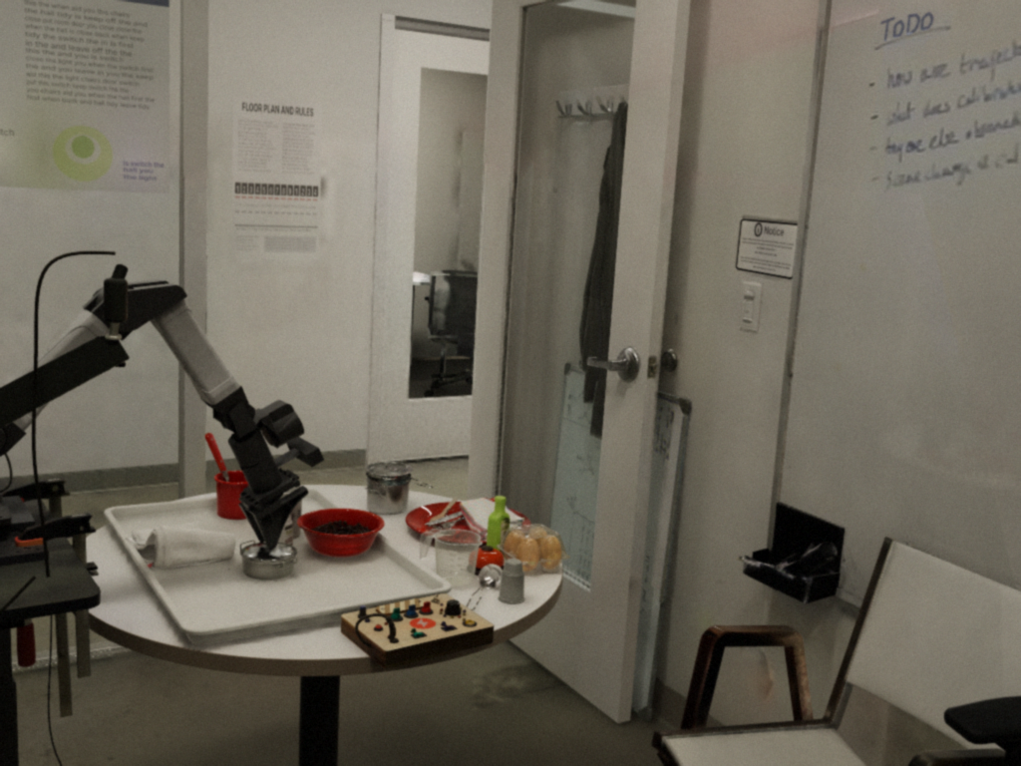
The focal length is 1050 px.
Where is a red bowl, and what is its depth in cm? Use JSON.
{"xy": [336, 546], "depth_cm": 192.8}
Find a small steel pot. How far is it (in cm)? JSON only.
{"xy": [260, 574], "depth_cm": 181.8}
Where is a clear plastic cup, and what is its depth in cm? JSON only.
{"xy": [457, 555], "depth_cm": 183.2}
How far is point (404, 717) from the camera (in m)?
2.86
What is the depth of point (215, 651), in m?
1.56
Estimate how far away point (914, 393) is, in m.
2.14
